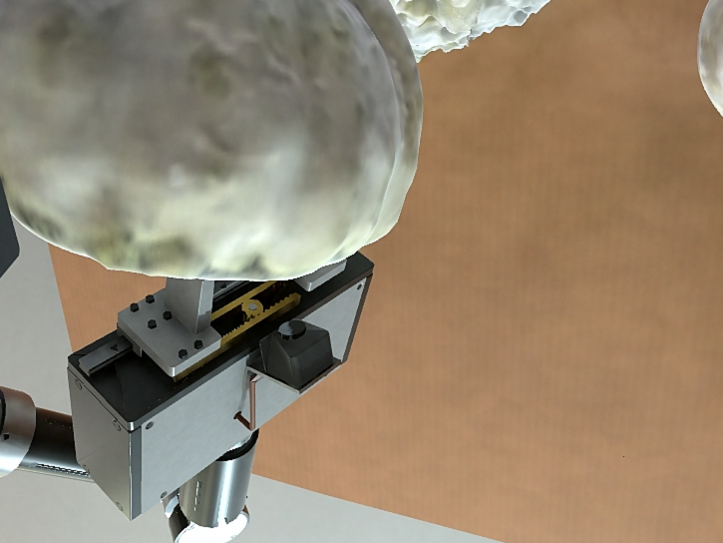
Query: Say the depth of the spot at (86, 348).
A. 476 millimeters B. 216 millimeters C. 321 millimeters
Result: C.
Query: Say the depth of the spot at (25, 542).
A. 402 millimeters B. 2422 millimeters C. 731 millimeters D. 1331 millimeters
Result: D.
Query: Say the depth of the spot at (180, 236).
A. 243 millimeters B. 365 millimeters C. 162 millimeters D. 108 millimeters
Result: C.
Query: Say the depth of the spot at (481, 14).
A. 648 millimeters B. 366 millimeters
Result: B.
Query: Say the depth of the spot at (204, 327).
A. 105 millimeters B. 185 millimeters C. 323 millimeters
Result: C.
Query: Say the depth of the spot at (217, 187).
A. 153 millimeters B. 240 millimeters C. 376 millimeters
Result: A.
